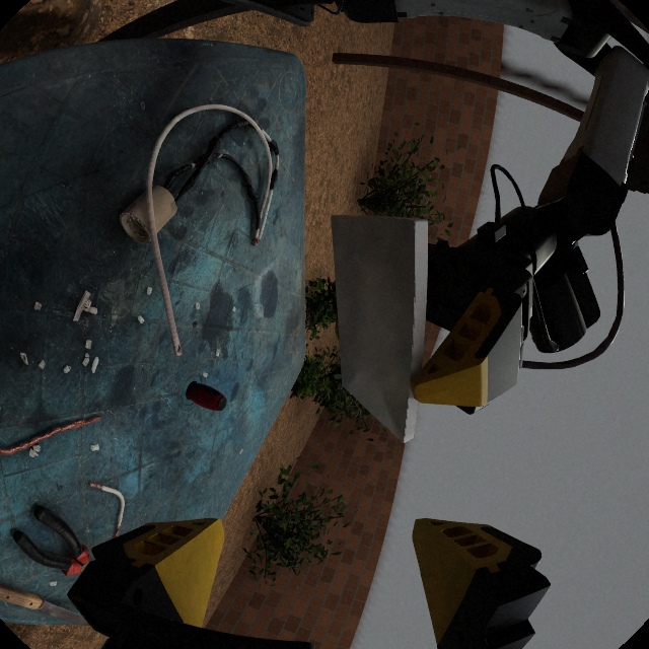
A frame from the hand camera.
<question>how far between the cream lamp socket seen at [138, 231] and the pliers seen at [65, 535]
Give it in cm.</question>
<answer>29</answer>
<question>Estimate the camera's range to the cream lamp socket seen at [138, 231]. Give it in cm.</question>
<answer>22</answer>
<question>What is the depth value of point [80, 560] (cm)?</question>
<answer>17</answer>
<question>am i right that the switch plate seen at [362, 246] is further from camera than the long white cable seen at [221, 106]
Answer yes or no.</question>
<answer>no</answer>
